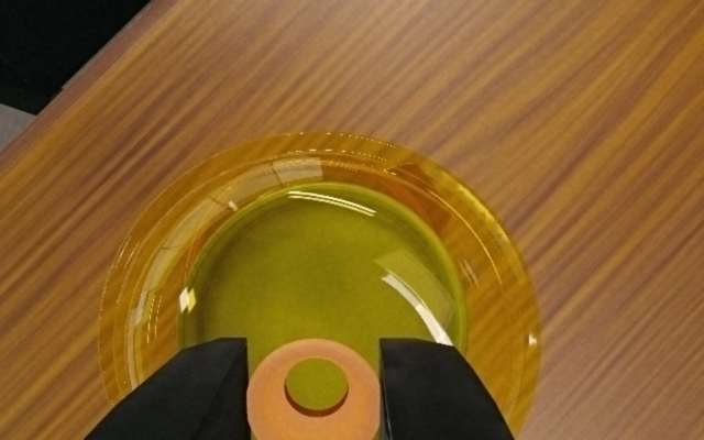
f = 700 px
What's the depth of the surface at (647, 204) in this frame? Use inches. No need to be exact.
About 10 in.

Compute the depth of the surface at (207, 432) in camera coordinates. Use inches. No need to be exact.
About 4 in.

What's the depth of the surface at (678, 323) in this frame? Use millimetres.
About 260 mm.

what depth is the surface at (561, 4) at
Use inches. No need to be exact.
About 10 in.

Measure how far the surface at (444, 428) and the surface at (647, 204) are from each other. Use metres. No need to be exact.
About 0.20 m.

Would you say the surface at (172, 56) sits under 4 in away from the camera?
No.

